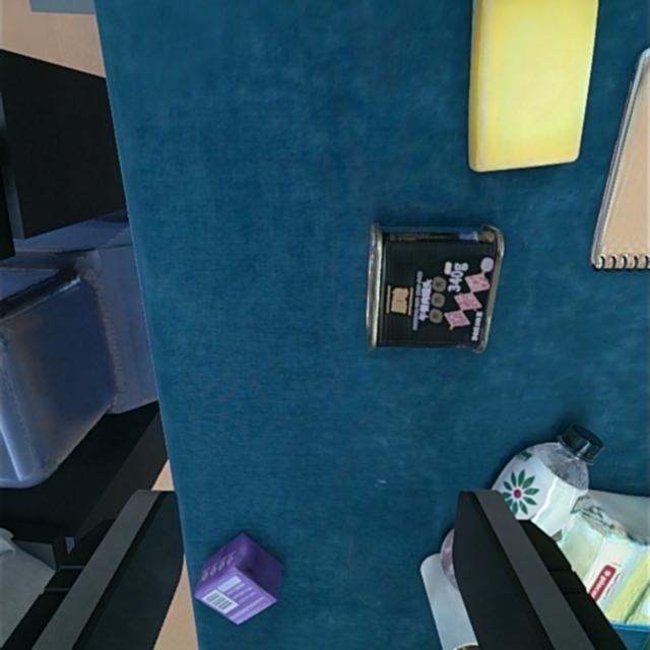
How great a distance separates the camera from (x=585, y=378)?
0.389m

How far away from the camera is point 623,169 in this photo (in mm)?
304

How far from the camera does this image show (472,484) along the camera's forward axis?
444 mm

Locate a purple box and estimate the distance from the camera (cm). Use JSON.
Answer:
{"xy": [254, 585], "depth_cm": 45.4}

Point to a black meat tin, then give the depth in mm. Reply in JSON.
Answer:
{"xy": [407, 307], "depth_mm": 316}

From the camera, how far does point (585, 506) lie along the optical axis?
0.405 meters

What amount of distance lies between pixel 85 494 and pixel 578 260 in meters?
0.634

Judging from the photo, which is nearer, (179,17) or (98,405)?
(179,17)

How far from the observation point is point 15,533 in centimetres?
47.9

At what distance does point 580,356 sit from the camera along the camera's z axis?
1.247 ft

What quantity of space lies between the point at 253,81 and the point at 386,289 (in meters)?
0.178

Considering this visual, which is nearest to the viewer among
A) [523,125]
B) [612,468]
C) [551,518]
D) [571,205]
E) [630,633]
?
[523,125]

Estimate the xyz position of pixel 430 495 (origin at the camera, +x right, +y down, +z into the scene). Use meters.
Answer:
(0.114, 0.184, 0.452)

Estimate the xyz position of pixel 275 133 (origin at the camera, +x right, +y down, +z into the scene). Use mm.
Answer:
(-37, -144, 314)

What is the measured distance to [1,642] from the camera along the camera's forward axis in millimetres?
427

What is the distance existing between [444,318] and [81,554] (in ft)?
0.931

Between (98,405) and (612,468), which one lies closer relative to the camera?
(612,468)

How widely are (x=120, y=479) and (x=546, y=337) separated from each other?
1.942 feet

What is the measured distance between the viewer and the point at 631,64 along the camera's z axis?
0.949 ft
